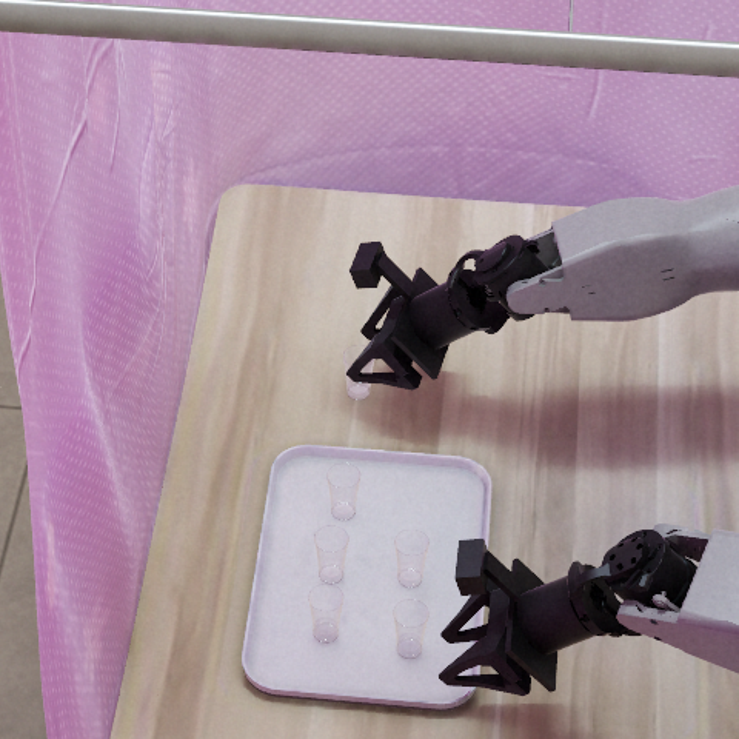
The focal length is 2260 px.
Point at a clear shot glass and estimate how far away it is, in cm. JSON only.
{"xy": [347, 498], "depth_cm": 220.5}
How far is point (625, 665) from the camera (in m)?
2.105
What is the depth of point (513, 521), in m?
2.232
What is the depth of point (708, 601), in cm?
183.0
